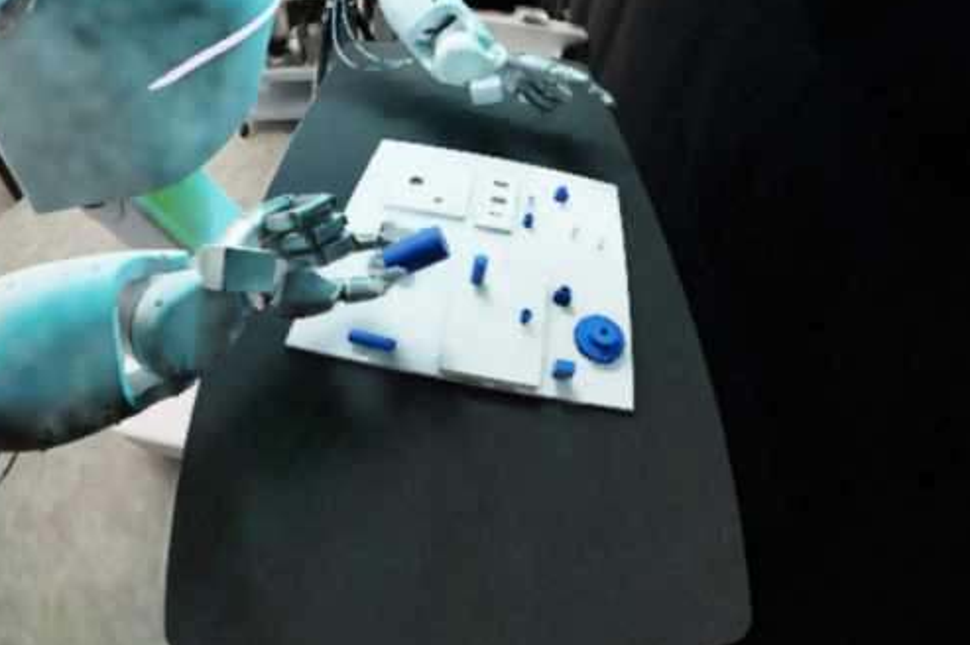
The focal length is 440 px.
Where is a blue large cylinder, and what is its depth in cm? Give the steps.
Position in the image: (433, 246)
Edge pixels: (385, 265), (446, 239)
Apparent span = √((446 − 385)² + (265 − 239)²) = 66 px
Real span ≈ 6.1 cm
Depth = focal length × real span / apparent span = 440 × 6.1 / 66 = 40.7 cm
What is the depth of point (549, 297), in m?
0.518
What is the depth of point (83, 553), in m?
0.776
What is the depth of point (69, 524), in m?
0.807
